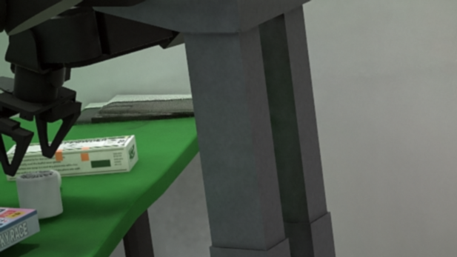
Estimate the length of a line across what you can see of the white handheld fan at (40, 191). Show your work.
Physical size: about 6.6 cm
Endpoints: (37, 171), (44, 218)
Size in the image = sqrt((44 - 37)^2 + (218 - 171)^2) = 48 px
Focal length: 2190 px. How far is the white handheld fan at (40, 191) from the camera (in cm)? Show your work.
Depth = focal length * physical size / size in the image = 2190 * 6.6 / 48 = 301.1 cm
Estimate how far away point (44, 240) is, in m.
2.79
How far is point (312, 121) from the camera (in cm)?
245.0
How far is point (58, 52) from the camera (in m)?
2.76
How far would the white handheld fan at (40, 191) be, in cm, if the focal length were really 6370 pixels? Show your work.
Depth = focal length * physical size / size in the image = 6370 * 6.6 / 48 = 875.9 cm
